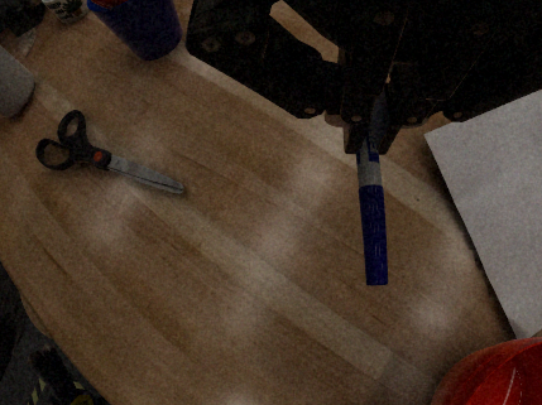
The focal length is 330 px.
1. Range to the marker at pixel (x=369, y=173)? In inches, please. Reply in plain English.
Its depth is about 5.8 in.
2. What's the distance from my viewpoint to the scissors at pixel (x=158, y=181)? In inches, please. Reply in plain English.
About 10.9 in from the camera.
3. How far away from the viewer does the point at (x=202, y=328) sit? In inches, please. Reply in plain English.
Close to 9.8 in.
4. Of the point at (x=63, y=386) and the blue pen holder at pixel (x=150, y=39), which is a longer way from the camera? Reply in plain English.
That's the point at (x=63, y=386).
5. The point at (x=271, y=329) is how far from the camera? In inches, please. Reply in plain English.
Depth: 9.6 in.
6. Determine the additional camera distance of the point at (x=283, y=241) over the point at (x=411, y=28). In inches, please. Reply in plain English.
It's 7.3 in farther away.
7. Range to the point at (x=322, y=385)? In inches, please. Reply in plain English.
The camera is 9.0 in from the point at (x=322, y=385).
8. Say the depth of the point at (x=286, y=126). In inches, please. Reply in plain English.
11.2 in or so.
